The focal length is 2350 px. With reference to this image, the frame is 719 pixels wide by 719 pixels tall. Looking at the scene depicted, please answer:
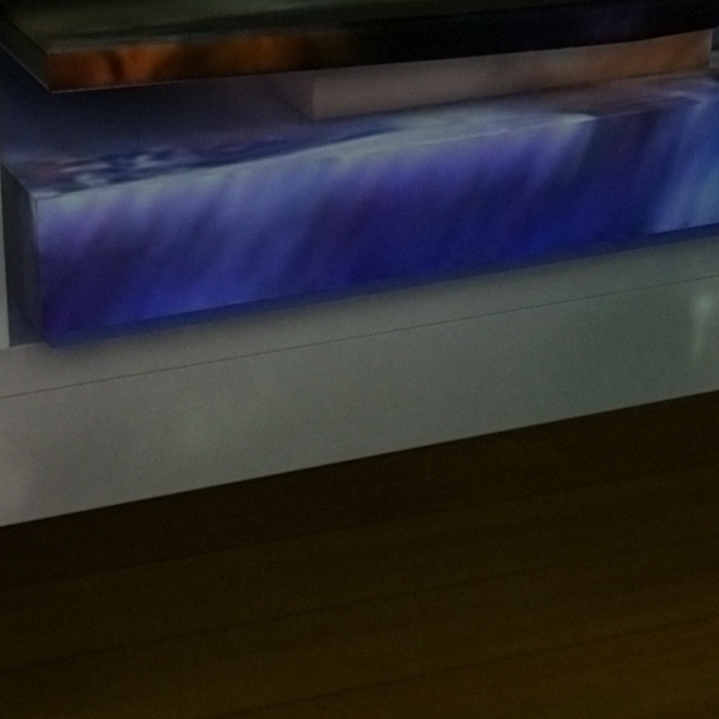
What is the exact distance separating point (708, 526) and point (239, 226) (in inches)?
13.42

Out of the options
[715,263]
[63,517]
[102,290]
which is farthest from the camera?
[63,517]

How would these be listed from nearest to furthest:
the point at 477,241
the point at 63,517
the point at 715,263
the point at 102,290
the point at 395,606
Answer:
the point at 102,290
the point at 477,241
the point at 715,263
the point at 395,606
the point at 63,517

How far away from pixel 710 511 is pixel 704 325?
7.95 inches

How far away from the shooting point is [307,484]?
0.98 metres

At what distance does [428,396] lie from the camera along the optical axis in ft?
2.44

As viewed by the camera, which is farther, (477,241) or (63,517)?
(63,517)

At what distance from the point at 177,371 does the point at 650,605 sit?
26.8cm

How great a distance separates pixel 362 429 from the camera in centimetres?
73.7

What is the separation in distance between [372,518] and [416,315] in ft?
0.79

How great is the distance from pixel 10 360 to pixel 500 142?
16.1 cm

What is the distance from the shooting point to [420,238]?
70.8 cm

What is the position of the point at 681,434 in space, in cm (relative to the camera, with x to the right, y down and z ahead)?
(14.0, 3.3, 103.0)

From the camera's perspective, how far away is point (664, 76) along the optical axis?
0.76m

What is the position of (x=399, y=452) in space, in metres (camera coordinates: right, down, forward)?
(0.017, 0.040, 1.011)

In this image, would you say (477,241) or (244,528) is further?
(244,528)

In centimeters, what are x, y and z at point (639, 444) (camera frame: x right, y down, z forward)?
(12.1, 3.7, 102.1)

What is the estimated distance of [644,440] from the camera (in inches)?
40.34

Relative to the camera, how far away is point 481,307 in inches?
29.05

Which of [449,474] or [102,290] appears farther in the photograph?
[449,474]

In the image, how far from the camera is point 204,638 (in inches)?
34.11

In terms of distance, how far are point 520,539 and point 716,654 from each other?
10.9 centimetres

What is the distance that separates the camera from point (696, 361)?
782 millimetres
